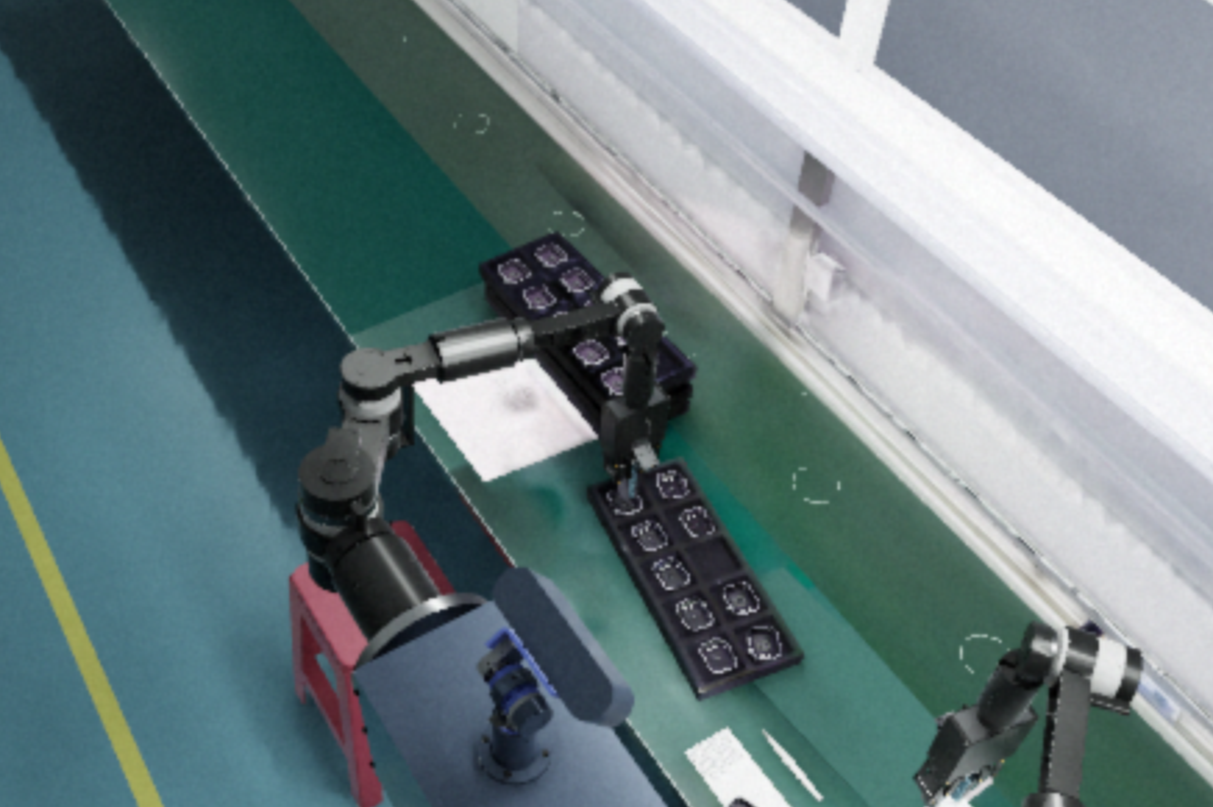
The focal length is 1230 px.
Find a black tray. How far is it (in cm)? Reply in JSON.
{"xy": [719, 557], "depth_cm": 190.8}
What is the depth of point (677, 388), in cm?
206.2
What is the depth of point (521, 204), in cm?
245.3
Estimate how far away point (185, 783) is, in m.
2.464
